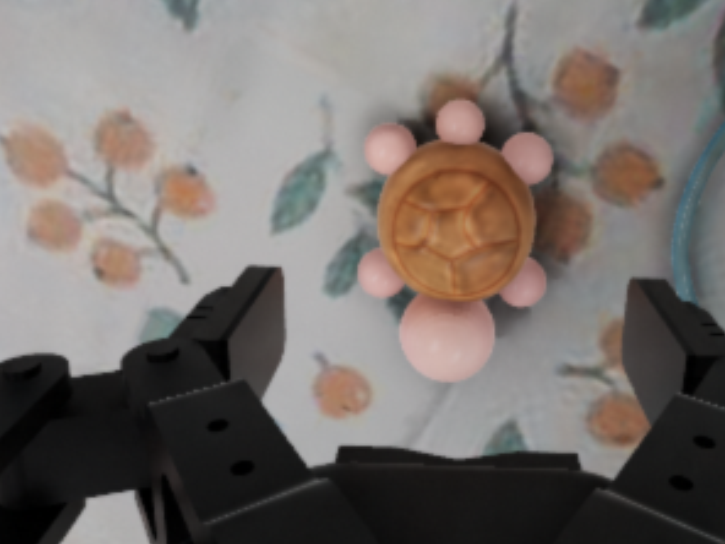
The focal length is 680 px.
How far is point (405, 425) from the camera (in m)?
0.24
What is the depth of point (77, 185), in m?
0.22
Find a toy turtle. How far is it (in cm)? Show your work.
Pixel: (456, 236)
Edge pixels: (445, 381), (462, 100)
Span in pixels = sqrt((462 - 445)^2 + (381 - 100)^2) = 282 px
Actual span: about 8.5 cm
Depth = focal length * actual span / span in pixels = 680 * 8.5 / 282 = 20.5 cm
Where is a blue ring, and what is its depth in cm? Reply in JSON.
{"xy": [694, 187], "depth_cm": 21.5}
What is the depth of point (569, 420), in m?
0.24
